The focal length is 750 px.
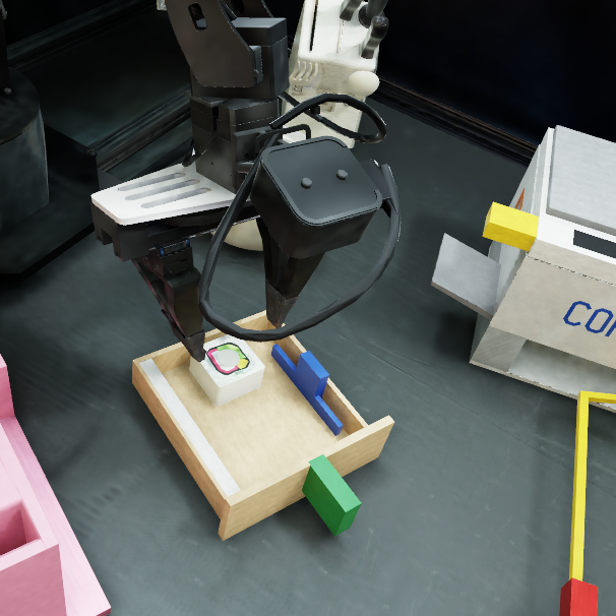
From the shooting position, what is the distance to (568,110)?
76.0 centimetres

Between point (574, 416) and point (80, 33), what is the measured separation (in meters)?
0.619

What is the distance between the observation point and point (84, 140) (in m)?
0.687

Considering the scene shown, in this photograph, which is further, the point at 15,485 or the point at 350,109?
the point at 350,109

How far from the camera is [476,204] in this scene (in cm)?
73.0

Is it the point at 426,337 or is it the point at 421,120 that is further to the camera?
the point at 421,120

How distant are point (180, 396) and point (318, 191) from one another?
0.710 feet

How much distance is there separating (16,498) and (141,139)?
0.433 m

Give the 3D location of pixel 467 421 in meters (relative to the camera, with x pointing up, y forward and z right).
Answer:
(-0.082, 0.539, 0.114)

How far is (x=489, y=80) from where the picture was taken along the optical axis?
2.570 feet

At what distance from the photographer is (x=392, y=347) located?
576 mm

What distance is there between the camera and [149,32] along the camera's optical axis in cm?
85.0

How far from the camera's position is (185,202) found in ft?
1.281

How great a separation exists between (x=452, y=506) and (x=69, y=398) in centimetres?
26.0

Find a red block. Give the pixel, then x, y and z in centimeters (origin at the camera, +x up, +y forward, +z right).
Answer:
(584, 600), at (-16.0, 41.0, 15.2)

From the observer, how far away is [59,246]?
546mm

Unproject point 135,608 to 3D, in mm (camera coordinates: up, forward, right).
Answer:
(-163, 403, -94)

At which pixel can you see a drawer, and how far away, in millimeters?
[322,429], 505 millimeters

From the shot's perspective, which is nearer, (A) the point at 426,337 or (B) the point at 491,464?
(B) the point at 491,464

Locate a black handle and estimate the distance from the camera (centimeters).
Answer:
(381, 23), 61.1 centimeters
